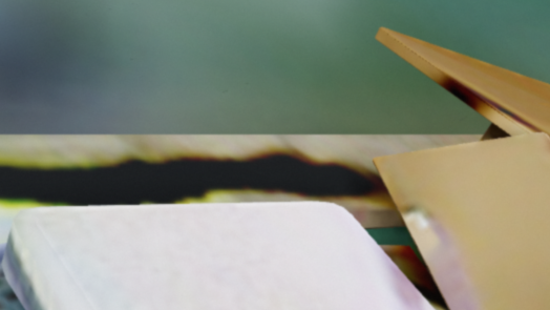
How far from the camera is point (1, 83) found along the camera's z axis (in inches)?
10.32

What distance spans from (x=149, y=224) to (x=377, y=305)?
0.055 metres

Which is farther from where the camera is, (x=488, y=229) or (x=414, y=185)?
(x=414, y=185)

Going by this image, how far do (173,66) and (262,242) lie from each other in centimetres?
10.8

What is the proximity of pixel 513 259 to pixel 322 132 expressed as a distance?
0.343 feet

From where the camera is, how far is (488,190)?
0.227 m

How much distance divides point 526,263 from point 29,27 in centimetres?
16.9

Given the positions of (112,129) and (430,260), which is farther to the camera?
(112,129)

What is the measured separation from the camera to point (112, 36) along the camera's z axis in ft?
0.976

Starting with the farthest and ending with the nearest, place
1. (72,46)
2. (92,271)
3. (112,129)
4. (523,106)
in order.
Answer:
(72,46) > (112,129) > (523,106) > (92,271)

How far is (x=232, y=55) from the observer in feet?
1.033

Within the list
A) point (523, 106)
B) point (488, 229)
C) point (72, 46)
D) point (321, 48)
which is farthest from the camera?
point (321, 48)

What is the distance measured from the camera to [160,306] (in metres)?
0.183

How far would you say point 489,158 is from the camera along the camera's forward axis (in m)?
0.233

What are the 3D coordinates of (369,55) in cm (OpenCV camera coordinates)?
(3.7, -3.9, 34.9)

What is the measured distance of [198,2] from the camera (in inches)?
13.04

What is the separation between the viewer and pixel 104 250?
0.188 meters

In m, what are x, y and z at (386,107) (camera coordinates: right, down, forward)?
(0.041, -0.017, 0.326)

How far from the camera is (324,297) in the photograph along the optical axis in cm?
20.2

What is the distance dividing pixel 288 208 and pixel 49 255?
6.1cm

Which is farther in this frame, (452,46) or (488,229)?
(452,46)

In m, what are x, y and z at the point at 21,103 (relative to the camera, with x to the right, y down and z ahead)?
(-0.073, -0.015, 0.259)
